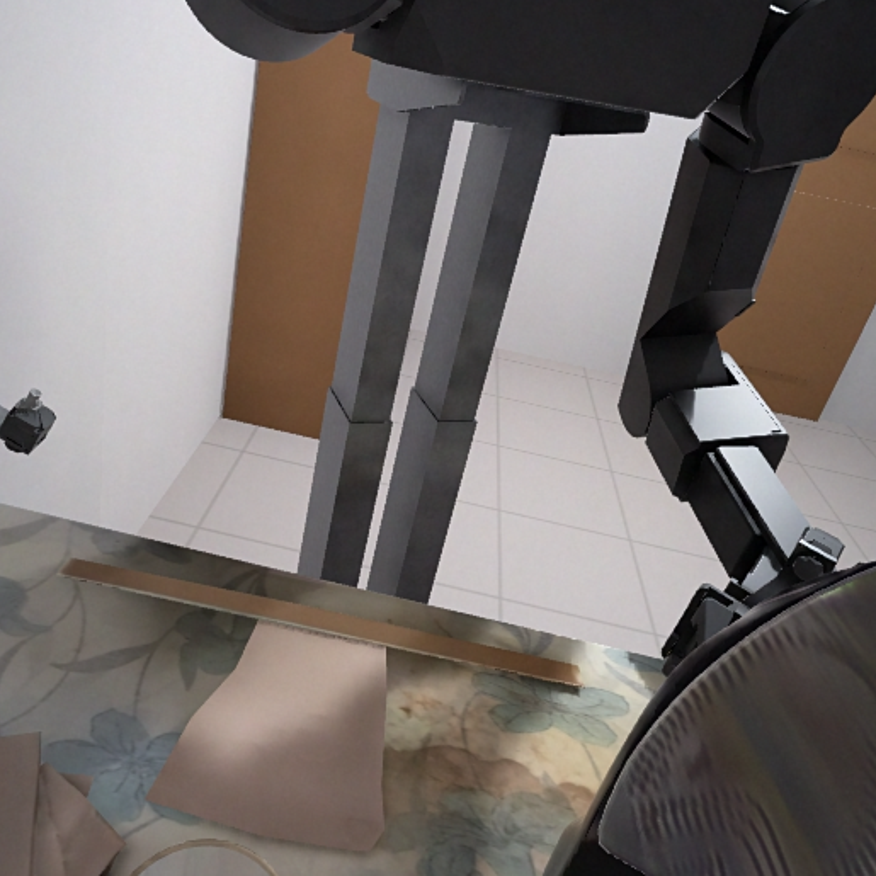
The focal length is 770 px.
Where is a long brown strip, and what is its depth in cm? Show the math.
Location: (152, 587)
Edges: (63, 565), (581, 676)
Size in the image = sqrt((581 - 63)^2 + (676 - 565)^2) = 530 px
Real size ≈ 45.3 cm
Distance = focal length * real size / size in the image = 770 * 45.3 / 530 = 65.8 cm
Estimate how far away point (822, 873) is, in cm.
36.8
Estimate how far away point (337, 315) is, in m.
2.307
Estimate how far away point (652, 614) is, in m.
2.015
